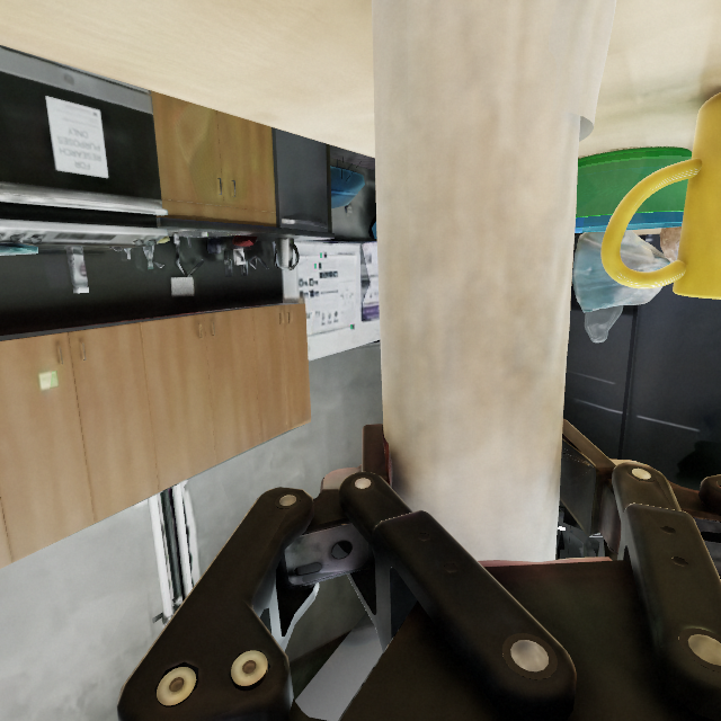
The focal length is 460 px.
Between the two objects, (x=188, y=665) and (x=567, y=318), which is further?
(x=567, y=318)

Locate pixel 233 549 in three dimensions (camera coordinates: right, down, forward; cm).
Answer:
(-2.5, 3.8, 9.2)

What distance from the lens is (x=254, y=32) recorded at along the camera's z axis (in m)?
0.151

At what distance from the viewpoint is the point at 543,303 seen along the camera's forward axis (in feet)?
0.374

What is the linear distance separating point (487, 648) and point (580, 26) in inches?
4.96

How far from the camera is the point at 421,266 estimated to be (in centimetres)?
11.7

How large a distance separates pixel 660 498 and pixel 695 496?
1.9 centimetres

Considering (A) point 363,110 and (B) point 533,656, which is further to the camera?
(A) point 363,110

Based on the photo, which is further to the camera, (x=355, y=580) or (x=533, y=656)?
(x=355, y=580)

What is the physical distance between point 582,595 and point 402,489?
0.205 ft

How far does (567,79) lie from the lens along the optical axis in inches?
4.09

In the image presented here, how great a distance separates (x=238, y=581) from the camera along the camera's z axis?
0.274 ft

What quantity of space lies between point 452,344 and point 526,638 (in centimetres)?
6.8

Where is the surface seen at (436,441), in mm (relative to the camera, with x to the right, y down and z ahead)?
(21, 22, 124)

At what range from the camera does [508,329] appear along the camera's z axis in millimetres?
113

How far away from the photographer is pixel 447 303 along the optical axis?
0.377ft

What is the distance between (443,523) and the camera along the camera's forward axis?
12.9 centimetres
